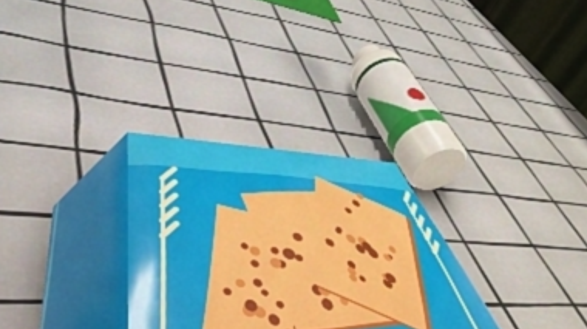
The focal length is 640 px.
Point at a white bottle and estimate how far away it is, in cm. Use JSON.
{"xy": [380, 98], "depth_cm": 35.2}
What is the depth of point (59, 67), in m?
0.299
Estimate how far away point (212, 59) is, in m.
0.357
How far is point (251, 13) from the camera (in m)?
0.417
